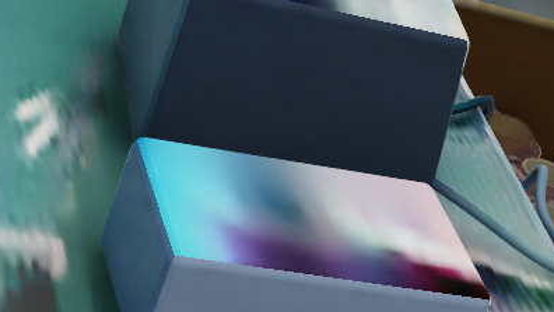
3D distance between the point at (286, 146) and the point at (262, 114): 1.7 centimeters
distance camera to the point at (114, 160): 70.8 centimeters
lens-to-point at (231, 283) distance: 59.0 centimeters
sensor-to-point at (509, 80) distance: 139.9 centimeters
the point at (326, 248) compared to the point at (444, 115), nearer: the point at (326, 248)
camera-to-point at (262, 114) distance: 70.5 centimeters
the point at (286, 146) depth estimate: 71.4 centimeters
